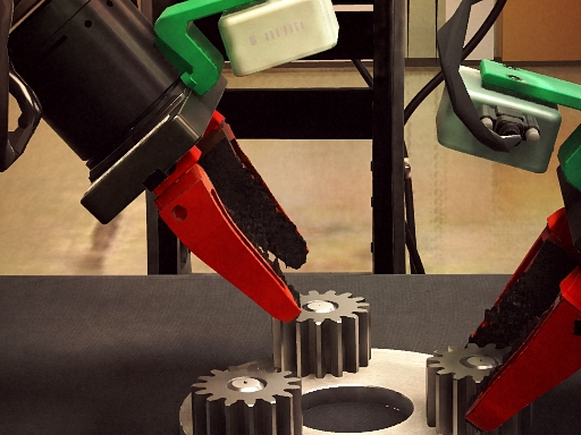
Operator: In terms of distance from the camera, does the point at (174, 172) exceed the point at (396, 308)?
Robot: No
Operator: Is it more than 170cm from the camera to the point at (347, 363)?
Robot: No
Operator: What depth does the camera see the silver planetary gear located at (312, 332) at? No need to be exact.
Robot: Depth: 82cm.
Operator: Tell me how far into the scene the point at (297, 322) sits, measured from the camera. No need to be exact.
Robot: Roughly 81cm.
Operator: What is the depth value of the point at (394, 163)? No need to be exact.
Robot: It's roughly 124cm from the lens.
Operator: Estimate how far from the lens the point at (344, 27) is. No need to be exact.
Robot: 124cm.
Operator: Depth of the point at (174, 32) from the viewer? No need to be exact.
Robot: 75cm, roughly.
